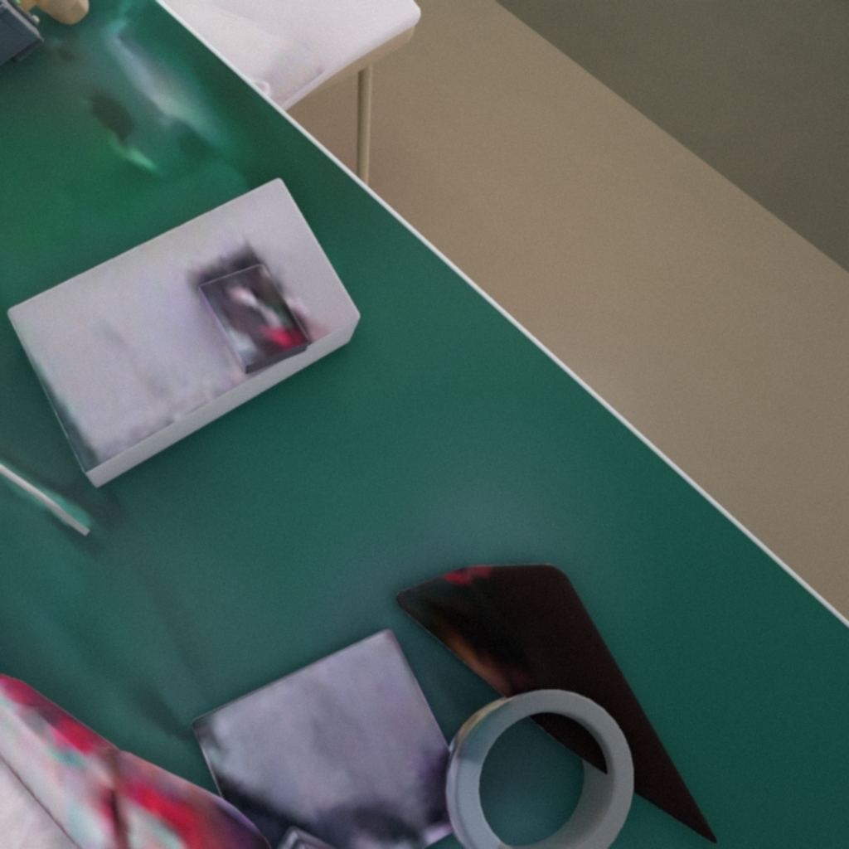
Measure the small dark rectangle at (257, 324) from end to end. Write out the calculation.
Actual size ~ 6.3 cm
Endpoints: (228, 275), (279, 362)
Size in the image = sqrt((279 - 228)**2 + (362 - 275)**2) = 101 px
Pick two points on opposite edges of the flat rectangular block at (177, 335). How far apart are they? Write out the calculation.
Actual size ~ 19.5 cm
Endpoints: (49, 400), (328, 260)
Size in the image = sqrt((328 - 49)**2 + (400 - 260)**2) = 312 px
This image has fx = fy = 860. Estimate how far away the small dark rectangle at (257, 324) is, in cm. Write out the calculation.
Depth = focal length * actual size / size in the image = 860 * 6.3 / 101 = 53.6 cm
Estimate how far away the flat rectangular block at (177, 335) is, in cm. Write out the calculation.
Depth = focal length * actual size / size in the image = 860 * 19.5 / 312 = 53.8 cm
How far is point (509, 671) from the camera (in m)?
0.53
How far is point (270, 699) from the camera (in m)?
0.51
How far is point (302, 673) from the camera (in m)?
0.52
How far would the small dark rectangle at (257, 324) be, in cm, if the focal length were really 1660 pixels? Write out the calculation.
Depth = focal length * actual size / size in the image = 1660 * 6.3 / 101 = 103.5 cm
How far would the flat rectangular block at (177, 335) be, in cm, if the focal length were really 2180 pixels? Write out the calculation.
Depth = focal length * actual size / size in the image = 2180 * 19.5 / 312 = 136.2 cm
